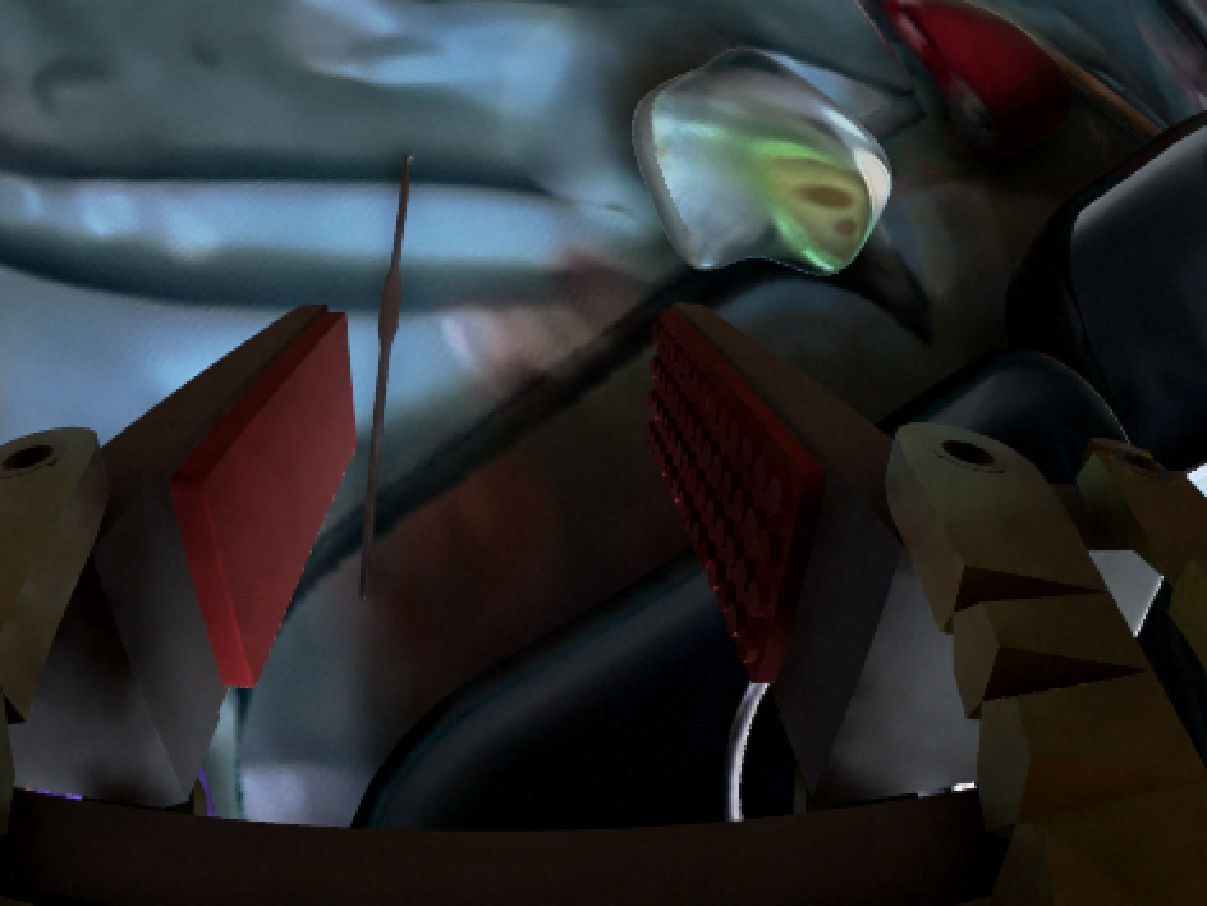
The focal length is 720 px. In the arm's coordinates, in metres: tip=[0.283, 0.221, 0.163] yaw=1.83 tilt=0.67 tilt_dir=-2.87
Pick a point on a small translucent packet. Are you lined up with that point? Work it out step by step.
Small translucent packet: at (783, 149)
Going straight down, the gripper lands at: (503, 493)
Gap right in the image ≈ 0.082 m
Gap up in the image ≈ 0.098 m
Image right, in the arm's axes = (cos(yaw), sin(yaw)) = (cos(1.83), sin(1.83)) = (-0.256, 0.967)
Image up, in the arm's axes = (-sin(yaw), cos(yaw)) = (-0.967, -0.256)
Move = gap right × image right + gap up × image up = 0.082 × (-0.256, 0.967) + 0.098 × (-0.967, -0.256) = (-0.116, 0.054) m
New position = tip + move = (0.283, 0.221) + (-0.116, 0.054) = (0.167, 0.275) m
Distance to move = √((-0.116)² + 0.054²) = 0.128 m
Lined up (within 0.02 m)? 0.128 ≥ 0.02, so no
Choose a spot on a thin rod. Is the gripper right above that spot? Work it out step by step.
Thin rod: at (366, 556)
Going straight down, the gripper lands at: (503, 493)
Gap right in the image ≈ -0.035 m
Gap up in the image ≈ -0.018 m
Image right, in the arm's axes = (cos(yaw), sin(yaw)) = (cos(1.83), sin(1.83)) = (-0.256, 0.967)
Image up, in the arm's axes = (-sin(yaw), cos(yaw)) = (-0.967, -0.256)
Move = gap right × image right + gap up × image up = -0.035 × (-0.256, 0.967) + (-0.018) × (-0.967, -0.256) = (0.026, -0.029) m
New position = tip + move = (0.283, 0.221) + (0.026, -0.029) = (0.309, 0.192) m
Distance to move = √(0.026² + (-0.029)²) = 0.039 m
Lined up (within 0.02 m)? 0.039 ≥ 0.02, so no
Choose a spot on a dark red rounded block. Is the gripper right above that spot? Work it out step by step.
Dark red rounded block: at (996, 83)
Going straight down, the gripper lands at: (503, 493)
Gap right in the image ≈ 0.189 m
Gap up in the image ≈ 0.161 m
Image right, in the arm's axes = (cos(yaw), sin(yaw)) = (cos(1.83), sin(1.83)) = (-0.256, 0.967)
Image up, in the arm's axes = (-sin(yaw), cos(yaw)) = (-0.967, -0.256)
Move = gap right × image right + gap up × image up = 0.189 × (-0.256, 0.967) + 0.161 × (-0.967, -0.256) = (-0.204, 0.142) m
New position = tip + move = (0.283, 0.221) + (-0.204, 0.142) = (0.079, 0.363) m
Distance to move = √((-0.204)² + 0.142²) = 0.249 m
Lined up (within 0.02 m)? 0.249 ≥ 0.02, so no
